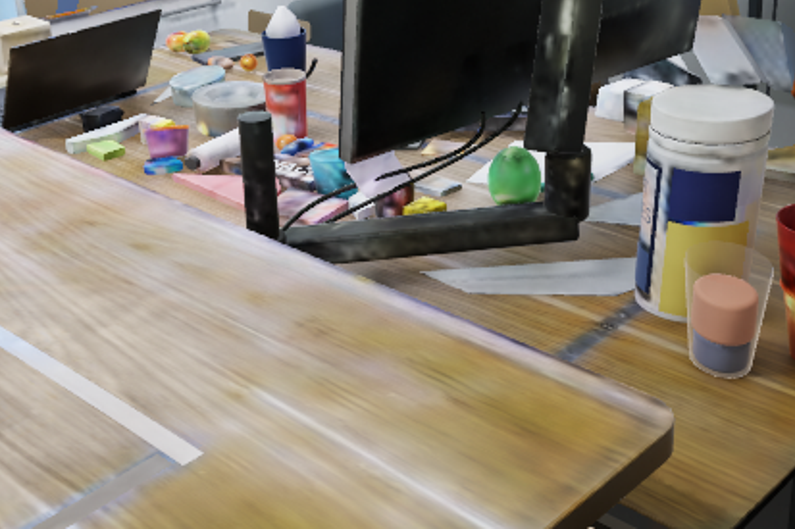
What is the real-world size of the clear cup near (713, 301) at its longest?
Approximately 122mm.
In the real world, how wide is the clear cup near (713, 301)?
Approximately 63mm.
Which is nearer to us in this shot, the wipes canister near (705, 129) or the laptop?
The wipes canister.
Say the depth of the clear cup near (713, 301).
Approximately 953mm.
